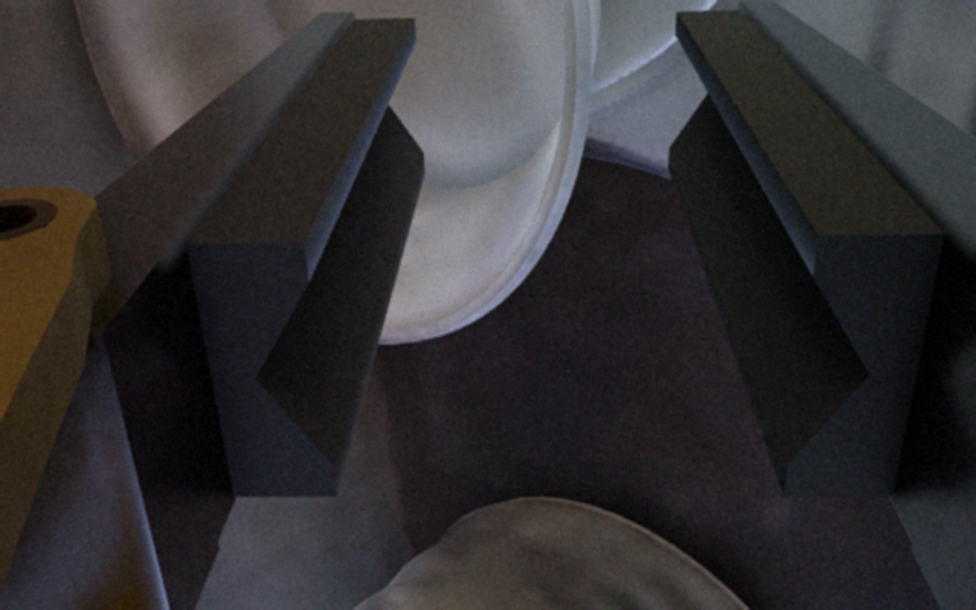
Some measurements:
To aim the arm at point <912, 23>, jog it 0.06 m right and 0.00 m up.
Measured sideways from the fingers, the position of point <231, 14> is 0.07 m left.
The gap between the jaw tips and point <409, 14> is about 0.08 m.
